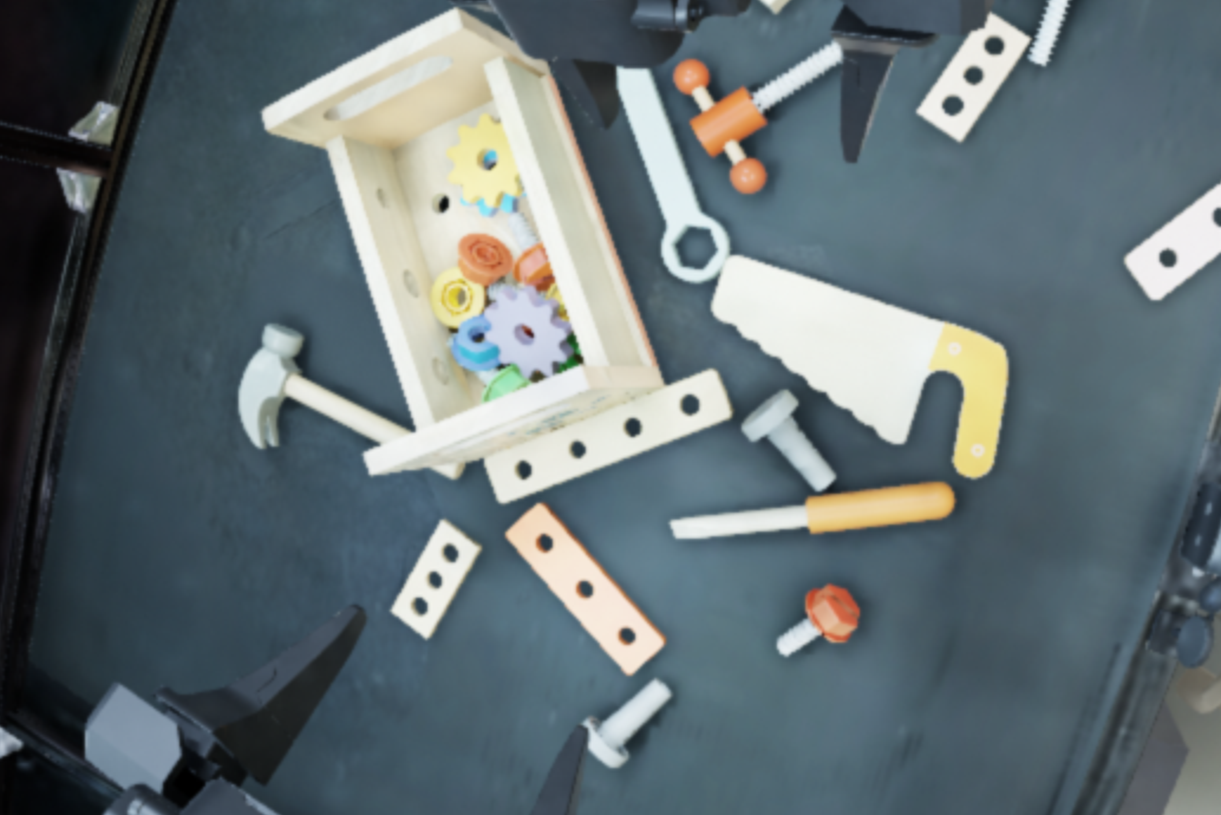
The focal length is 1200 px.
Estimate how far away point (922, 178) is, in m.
0.654
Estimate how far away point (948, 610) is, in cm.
64.0
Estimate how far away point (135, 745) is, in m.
0.328
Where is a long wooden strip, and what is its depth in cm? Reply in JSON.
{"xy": [603, 435], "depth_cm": 68.0}
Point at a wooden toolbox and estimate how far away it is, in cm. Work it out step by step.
Location: (419, 114)
Edges: (378, 47), (521, 441)
Size in the image = √((521 − 378)² + (441 − 47)²) = 419 px
Actual size ≈ 21.6 cm
Depth = focal length × actual size ÷ size in the image = 1200 × 21.6 ÷ 419 = 61.9 cm
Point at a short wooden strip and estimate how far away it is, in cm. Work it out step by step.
Location: (995, 64)
Edges: (938, 127), (1008, 26)
Size in the image = √((1008 − 938)² + (127 − 26)²) = 123 px
Actual size ≈ 6.9 cm
Depth = focal length × actual size ÷ size in the image = 1200 × 6.9 ÷ 123 = 67.3 cm
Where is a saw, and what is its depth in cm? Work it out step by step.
Location: (782, 315)
Edges: (715, 288), (1001, 417)
Size in the image = √((1001 − 715)² + (417 − 288)²) = 314 px
Actual size ≈ 17.2 cm
Depth = focal length × actual size ÷ size in the image = 1200 × 17.2 ÷ 314 = 65.7 cm
